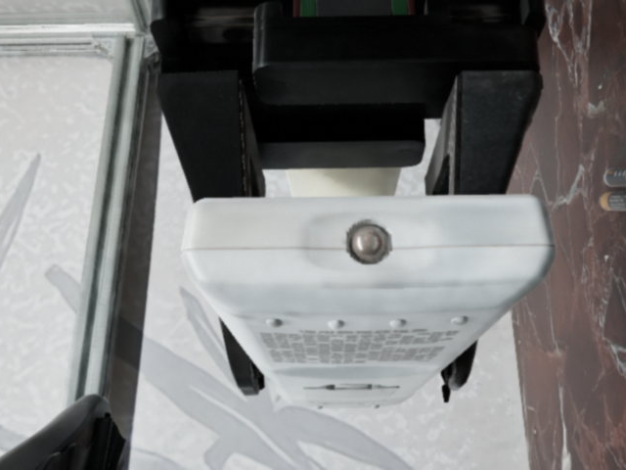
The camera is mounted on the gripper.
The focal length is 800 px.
The spot at (418, 97) lies at roughly 21.1cm from the camera.
The white remote control seen at (271, 281) appears at a camera distance of 10.2cm.
The camera sees the spot at (464, 339) at a depth of 13.1cm.
